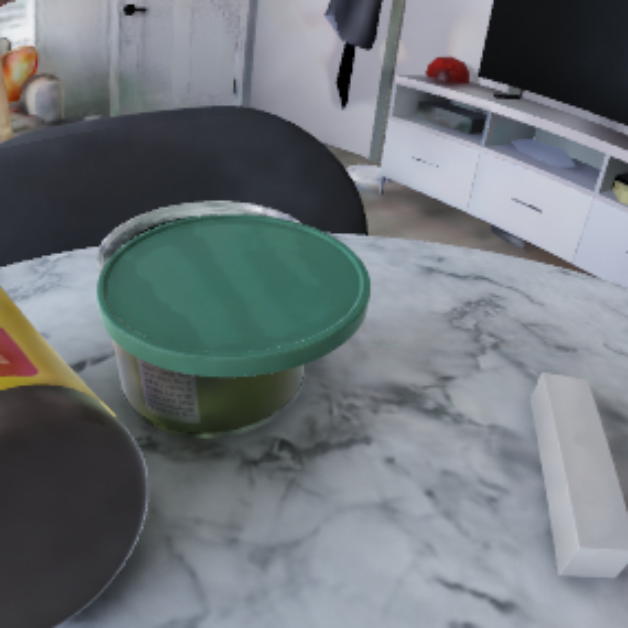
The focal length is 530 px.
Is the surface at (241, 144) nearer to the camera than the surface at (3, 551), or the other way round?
The surface at (3, 551), I think.
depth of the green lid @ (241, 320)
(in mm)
About 149 mm from the camera.
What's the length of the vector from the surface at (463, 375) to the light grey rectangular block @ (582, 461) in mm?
Looks like 78 mm.
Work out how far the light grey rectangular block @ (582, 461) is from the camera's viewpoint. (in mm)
Somewhere near 174 mm.
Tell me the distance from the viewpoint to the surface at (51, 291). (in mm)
Somewhere near 286 mm.
